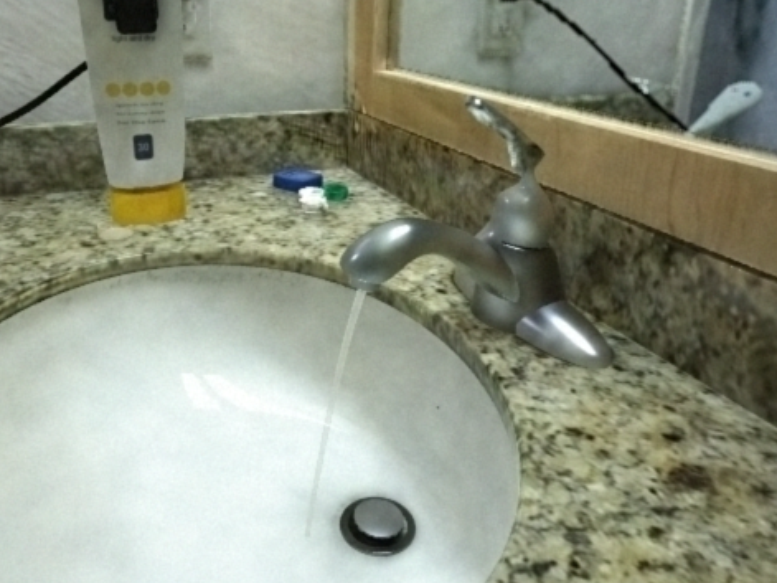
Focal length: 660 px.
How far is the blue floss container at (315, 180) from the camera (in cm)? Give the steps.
Real size ≈ 6.0 cm
Edges: (272, 180), (322, 180)
Size in the image = 322 - 272 = 50 px
Depth = focal length · real size / size in the image = 660 · 6.0 / 50 = 79.2 cm
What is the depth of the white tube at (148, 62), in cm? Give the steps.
Real size ≈ 5.3 cm
Edges: (87, 64), (182, 61)
Size in the image = √((182 - 87)² + (64 - 61)²) = 95 px
Depth = focal length · real size / size in the image = 660 · 5.3 / 95 = 36.8 cm
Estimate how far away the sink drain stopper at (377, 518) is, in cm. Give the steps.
Real size ≈ 3.7 cm
Edges: (361, 502), (395, 536)
Size in the image = √((395 - 361)² + (536 - 502)²) = 48 px
Depth = focal length · real size / size in the image = 660 · 3.7 / 48 = 50.9 cm
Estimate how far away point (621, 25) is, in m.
0.452
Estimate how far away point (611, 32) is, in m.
0.461
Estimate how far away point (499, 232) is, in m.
0.454
